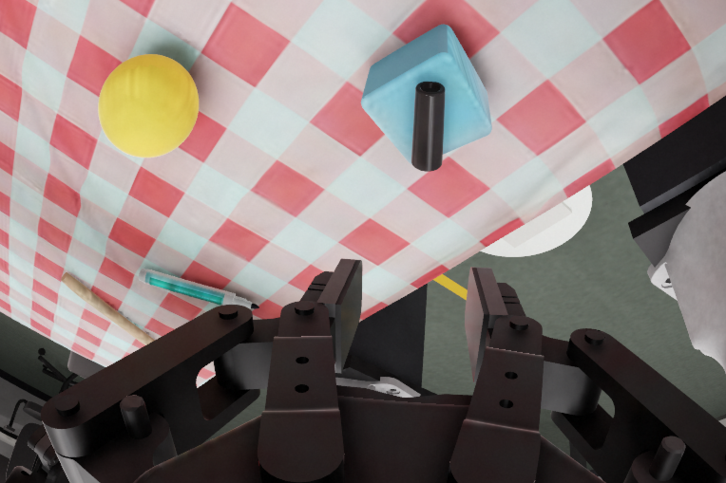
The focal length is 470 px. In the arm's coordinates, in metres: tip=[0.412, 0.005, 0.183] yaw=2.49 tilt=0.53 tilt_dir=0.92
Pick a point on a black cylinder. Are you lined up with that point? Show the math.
Black cylinder: pixel (428, 123)
Spot straight below the gripper: (424, 125)
Gap right in the picture ≈ 0.002 m
Gap up in the picture ≈ 0.000 m
Picture right, in the arm's axes = (cos(yaw), sin(yaw)) = (cos(2.49), sin(2.49)) = (-0.795, 0.606)
Picture up, in the arm's axes = (-sin(yaw), cos(yaw)) = (-0.606, -0.795)
Move = gap right × picture right + gap up × picture up = 0.002 × (-0.795, 0.606) + 0.000 × (-0.606, -0.795) = (-0.002, 0.001) m
Target = tip + move = (0.412, 0.005) + (-0.002, 0.001) = (0.410, 0.006) m
Distance to move = √((-0.002)² + 0.001²) = 0.002 m
Lined up (within 0.02 m)? 0.002 < 0.02, so yes
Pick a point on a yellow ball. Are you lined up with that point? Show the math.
Yellow ball: pixel (128, 104)
Spot straight below the gripper: (424, 125)
Gap right in the picture ≈ -0.155 m
Gap up in the picture ≈ 0.014 m
Picture right, in the arm's axes = (cos(yaw), sin(yaw)) = (cos(2.49), sin(2.49)) = (-0.795, 0.606)
Picture up, in the arm's axes = (-sin(yaw), cos(yaw)) = (-0.606, -0.795)
Move = gap right × picture right + gap up × picture up = -0.155 × (-0.795, 0.606) + 0.014 × (-0.606, -0.795) = (0.115, -0.105) m
Target = tip + move = (0.412, 0.005) + (0.115, -0.105) = (0.527, -0.100) m
Distance to move = √(0.115² + (-0.105)²) = 0.156 m
Lined up (within 0.02 m)? 0.156 ≥ 0.02, so no
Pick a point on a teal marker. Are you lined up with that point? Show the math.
Teal marker: pixel (219, 299)
Spot straight below the gripper: (424, 125)
Gap right in the picture ≈ -0.186 m
Gap up in the picture ≈ -0.234 m
Picture right, in the arm's axes = (cos(yaw), sin(yaw)) = (cos(2.49), sin(2.49)) = (-0.795, 0.606)
Picture up, in the arm's axes = (-sin(yaw), cos(yaw)) = (-0.606, -0.795)
Move = gap right × picture right + gap up × picture up = -0.186 × (-0.795, 0.606) + (-0.234) × (-0.606, -0.795) = (0.290, 0.073) m
Target = tip + move = (0.412, 0.005) + (0.290, 0.073) = (0.702, 0.078) m
Distance to move = √(0.290² + 0.073²) = 0.299 m
Lined up (within 0.02 m)? 0.299 ≥ 0.02, so no
